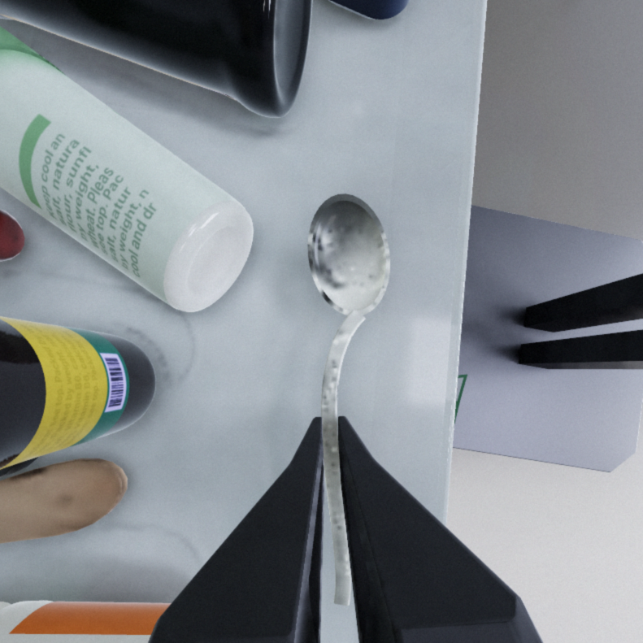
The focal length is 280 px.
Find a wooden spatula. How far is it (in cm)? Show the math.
Position in the image: (64, 490)
Edges: (10, 477), (26, 539)
Apparent size = sqrt((26 - 10)^2 + (539 - 477)^2) = 64 px
Actual size: about 3.1 cm
Distance = focal length * actual size / apparent size = 280 * 3.1 / 64 = 13.6 cm
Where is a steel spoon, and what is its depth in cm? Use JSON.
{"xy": [339, 236], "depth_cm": 11.3}
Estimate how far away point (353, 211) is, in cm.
10.8
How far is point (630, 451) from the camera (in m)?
0.700
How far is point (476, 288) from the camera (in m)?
0.687
